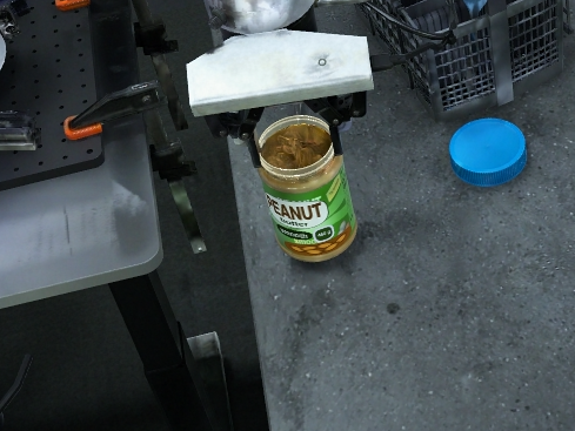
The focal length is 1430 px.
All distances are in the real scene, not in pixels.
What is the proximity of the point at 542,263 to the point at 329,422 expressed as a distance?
0.241 m

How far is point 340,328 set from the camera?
1.265 m

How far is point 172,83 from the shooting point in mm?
1726

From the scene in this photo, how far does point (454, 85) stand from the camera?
1372mm

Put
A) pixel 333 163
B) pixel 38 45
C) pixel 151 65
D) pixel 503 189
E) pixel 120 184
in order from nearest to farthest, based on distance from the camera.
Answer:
pixel 333 163 → pixel 503 189 → pixel 120 184 → pixel 38 45 → pixel 151 65

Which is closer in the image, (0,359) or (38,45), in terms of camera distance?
(38,45)

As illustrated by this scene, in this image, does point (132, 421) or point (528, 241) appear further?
point (132, 421)

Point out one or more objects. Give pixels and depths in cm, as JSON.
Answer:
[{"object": "peanut butter jar", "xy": [302, 188], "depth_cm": 121.6}, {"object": "blue jar lid", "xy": [492, 163], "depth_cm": 133.6}]

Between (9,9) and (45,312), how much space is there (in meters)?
1.118

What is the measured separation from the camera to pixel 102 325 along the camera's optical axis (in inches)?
101.74

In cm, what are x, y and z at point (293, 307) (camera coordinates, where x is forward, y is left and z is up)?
(129.0, -0.5, -8.3)

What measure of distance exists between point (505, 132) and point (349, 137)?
0.157 meters

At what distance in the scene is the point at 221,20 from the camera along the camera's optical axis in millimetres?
1071

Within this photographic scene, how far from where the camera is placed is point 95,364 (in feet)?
8.295

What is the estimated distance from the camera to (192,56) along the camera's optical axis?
3.027 metres

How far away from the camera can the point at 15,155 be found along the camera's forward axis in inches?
57.82

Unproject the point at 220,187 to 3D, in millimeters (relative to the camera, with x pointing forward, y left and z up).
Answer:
(2758, 129, 54)

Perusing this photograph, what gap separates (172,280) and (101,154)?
46.81 inches
